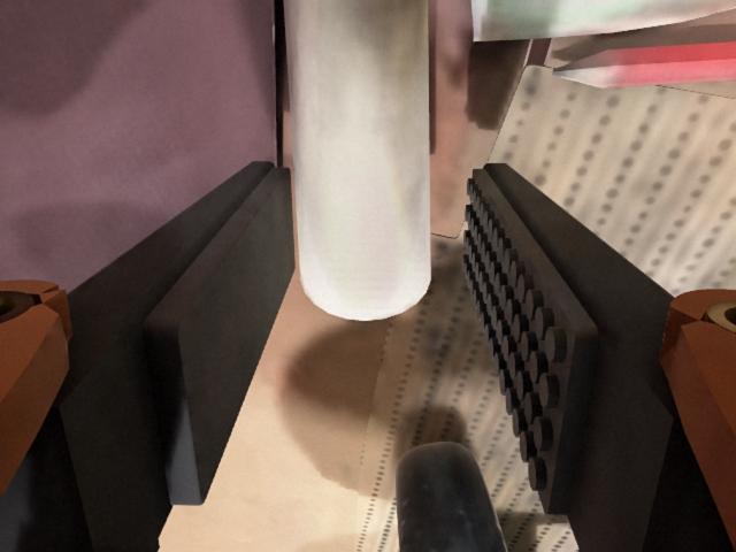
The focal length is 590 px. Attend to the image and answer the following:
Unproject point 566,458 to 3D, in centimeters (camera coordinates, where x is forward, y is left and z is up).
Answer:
(5.3, -1.8, -1.6)

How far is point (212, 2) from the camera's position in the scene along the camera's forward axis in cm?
9.5

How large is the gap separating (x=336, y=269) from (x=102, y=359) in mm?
64

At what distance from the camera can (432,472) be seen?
0.16 meters

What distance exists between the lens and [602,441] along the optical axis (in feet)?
0.15

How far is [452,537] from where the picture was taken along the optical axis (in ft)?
0.43

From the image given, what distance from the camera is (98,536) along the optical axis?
4.2cm

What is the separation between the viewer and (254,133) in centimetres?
12.0

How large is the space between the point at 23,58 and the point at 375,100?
0.05 m

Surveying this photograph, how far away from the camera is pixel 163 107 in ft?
0.32

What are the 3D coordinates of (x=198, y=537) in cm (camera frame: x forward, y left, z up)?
(29.1, 8.4, -13.0)

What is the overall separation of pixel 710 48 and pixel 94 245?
116 millimetres

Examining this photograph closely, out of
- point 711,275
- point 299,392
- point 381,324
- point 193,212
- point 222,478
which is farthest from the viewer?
point 222,478

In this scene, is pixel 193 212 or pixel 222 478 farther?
pixel 222 478

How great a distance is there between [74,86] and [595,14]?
0.285ft

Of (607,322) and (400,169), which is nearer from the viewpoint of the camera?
(607,322)

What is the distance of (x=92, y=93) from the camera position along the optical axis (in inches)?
3.33

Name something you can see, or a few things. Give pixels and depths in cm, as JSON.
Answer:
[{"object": "red pencil", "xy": [695, 64], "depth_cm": 10.8}]
